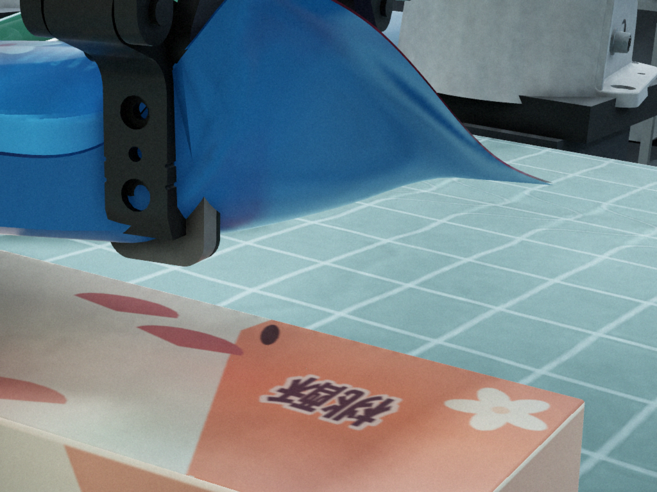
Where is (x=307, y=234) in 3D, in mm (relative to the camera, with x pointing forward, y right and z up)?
(566, -9, 5)

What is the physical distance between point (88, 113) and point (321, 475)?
83mm

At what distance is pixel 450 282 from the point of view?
0.51 m

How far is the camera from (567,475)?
11.20 inches

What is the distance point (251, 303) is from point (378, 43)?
0.24 m

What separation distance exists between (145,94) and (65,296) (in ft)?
0.32

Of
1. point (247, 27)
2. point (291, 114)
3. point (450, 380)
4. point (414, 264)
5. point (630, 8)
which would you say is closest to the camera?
point (247, 27)

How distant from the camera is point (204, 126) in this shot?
24.8cm

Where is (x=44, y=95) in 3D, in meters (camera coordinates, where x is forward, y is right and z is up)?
(0.263, -0.057, 0.030)

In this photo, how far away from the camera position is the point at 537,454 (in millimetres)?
262

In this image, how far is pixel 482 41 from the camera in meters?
0.83

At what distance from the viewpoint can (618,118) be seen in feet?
2.81

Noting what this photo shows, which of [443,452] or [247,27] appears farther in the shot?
[443,452]

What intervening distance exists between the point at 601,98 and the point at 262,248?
369mm

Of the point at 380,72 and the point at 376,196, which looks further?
the point at 376,196

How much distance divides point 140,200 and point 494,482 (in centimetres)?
8.6

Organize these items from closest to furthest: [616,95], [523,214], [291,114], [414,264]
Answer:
[291,114] → [414,264] → [523,214] → [616,95]

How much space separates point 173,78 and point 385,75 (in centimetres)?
4.3

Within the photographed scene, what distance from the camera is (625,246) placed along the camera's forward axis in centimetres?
58.0

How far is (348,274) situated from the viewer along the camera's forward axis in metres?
0.52

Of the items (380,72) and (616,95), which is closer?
(380,72)

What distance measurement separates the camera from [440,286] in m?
0.51

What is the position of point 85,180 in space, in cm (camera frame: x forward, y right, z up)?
(25.7, -4.8, 1.3)
